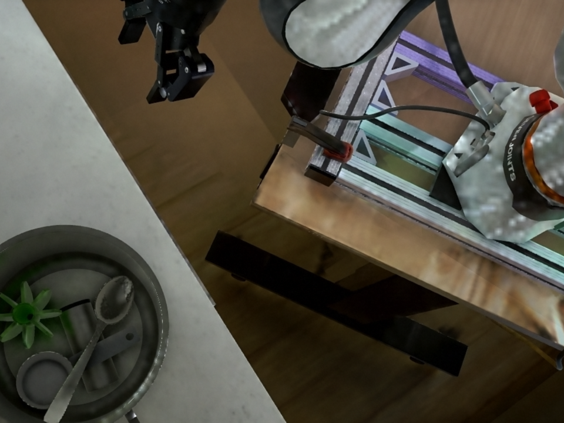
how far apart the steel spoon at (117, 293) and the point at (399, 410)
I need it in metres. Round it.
They're about 1.12 metres apart.
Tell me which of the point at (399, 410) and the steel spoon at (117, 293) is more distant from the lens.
I think the point at (399, 410).
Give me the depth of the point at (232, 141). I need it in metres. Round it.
Maybe 1.69 metres.
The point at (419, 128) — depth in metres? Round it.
Close to 0.96 metres.
